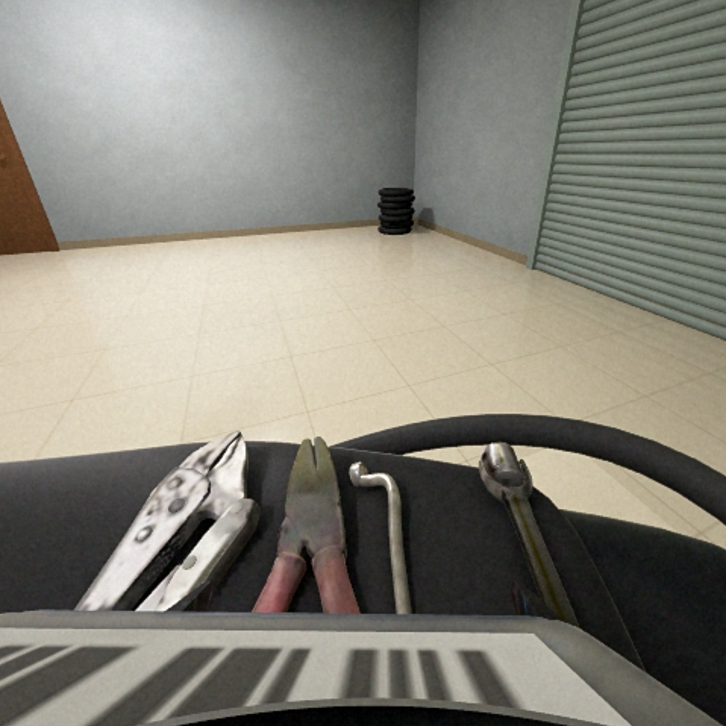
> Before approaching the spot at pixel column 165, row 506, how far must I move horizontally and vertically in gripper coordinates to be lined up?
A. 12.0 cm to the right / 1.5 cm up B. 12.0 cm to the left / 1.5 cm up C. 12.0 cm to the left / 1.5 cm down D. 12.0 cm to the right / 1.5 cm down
C.
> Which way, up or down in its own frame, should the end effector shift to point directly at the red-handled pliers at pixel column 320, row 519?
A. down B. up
A.
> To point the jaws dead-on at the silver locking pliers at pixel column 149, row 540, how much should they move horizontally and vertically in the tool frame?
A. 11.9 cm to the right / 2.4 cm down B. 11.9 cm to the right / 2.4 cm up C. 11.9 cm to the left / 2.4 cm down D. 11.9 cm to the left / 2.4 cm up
C.
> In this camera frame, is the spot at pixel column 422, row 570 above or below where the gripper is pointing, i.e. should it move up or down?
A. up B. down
B.
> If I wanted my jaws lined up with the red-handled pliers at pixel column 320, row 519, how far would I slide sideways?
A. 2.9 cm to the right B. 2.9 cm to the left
B.
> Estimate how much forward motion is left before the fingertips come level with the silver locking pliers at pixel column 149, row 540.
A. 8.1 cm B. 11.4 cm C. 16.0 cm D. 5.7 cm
D.
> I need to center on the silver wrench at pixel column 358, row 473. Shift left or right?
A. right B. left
B.
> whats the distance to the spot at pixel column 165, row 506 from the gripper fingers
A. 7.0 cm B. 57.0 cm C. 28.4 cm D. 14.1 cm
D.
